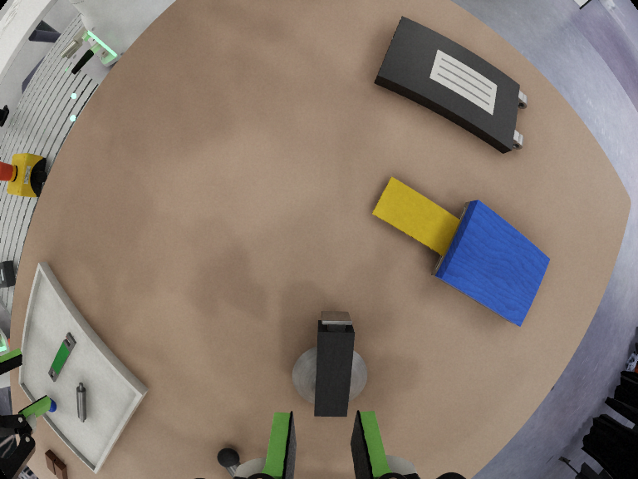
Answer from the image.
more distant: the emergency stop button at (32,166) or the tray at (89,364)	The emergency stop button.
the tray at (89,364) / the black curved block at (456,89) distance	41.8 cm.
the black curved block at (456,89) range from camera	16.8 cm.
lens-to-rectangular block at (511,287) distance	16.7 cm.
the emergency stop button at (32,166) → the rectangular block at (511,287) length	69.2 cm.
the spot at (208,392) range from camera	18.9 cm.
